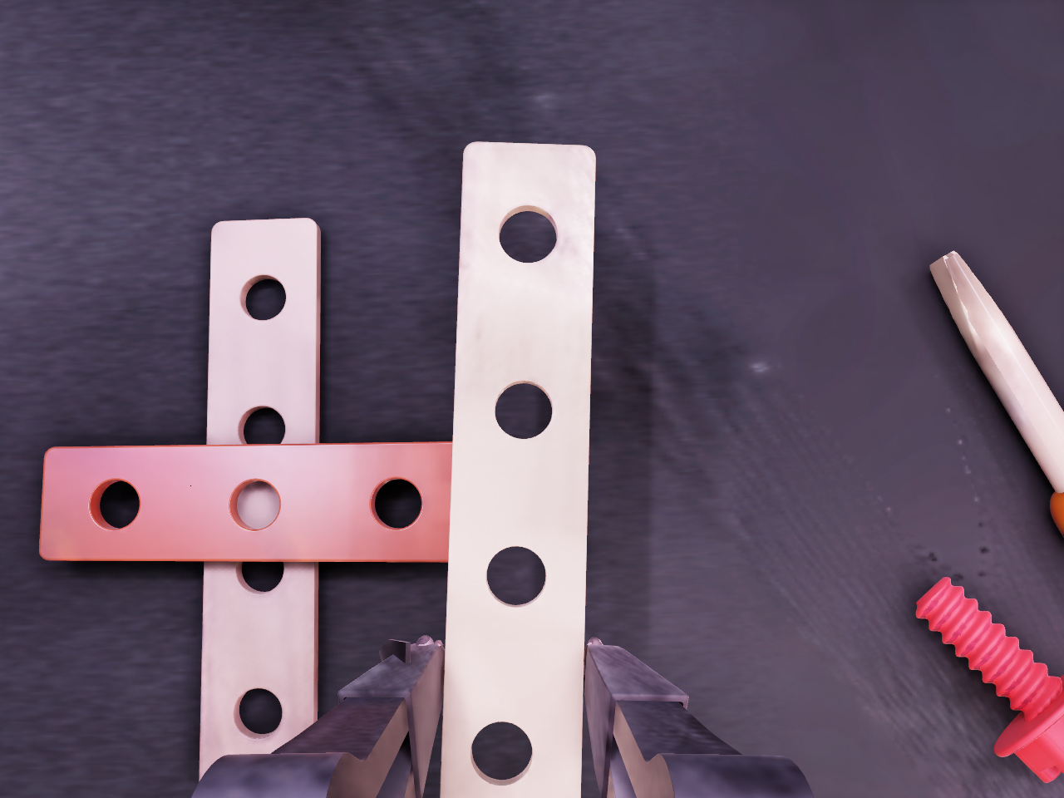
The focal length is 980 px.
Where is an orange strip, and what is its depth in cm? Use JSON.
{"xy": [175, 527], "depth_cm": 24.9}
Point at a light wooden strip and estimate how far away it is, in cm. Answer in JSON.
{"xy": [546, 637], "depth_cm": 20.0}
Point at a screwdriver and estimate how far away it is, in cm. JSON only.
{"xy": [955, 284], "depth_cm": 25.1}
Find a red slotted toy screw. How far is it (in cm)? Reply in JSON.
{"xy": [947, 606], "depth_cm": 24.3}
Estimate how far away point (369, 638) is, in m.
0.26
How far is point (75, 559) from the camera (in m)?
0.25
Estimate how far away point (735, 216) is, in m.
0.27
